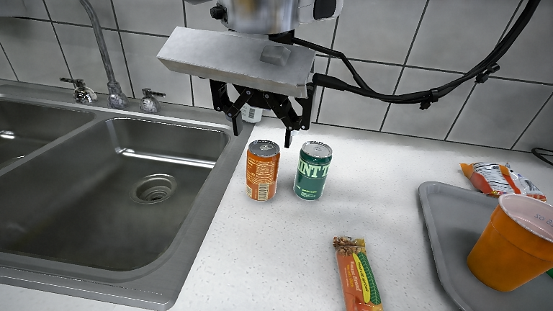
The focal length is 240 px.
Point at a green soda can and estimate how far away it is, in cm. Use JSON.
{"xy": [312, 174], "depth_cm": 41.0}
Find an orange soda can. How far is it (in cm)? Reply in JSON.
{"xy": [266, 175], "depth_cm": 39.8}
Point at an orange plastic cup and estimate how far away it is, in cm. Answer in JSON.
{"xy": [516, 224], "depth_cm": 28.3}
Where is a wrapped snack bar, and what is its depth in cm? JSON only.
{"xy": [366, 296], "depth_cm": 28.4}
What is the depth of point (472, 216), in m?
0.46
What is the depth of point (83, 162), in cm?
59.2
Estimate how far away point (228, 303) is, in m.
0.29
